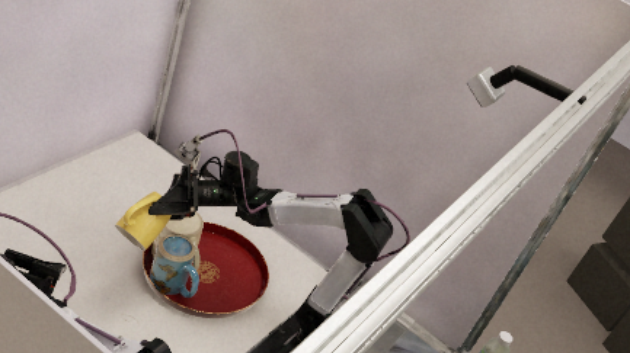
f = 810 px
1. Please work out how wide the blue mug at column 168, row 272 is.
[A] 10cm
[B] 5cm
A
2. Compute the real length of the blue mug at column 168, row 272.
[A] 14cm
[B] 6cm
A
